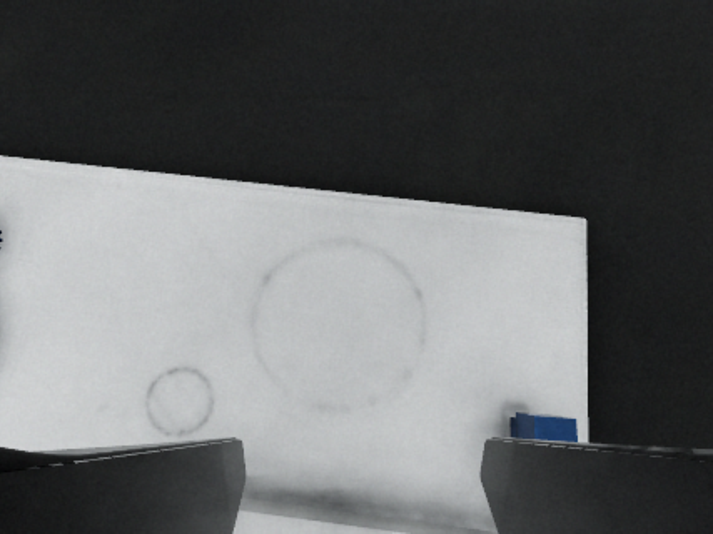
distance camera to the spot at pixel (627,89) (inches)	8
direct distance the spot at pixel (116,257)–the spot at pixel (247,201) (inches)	2
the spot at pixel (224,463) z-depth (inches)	3
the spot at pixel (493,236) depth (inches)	7
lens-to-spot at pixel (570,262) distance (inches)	7
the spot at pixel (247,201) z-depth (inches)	7
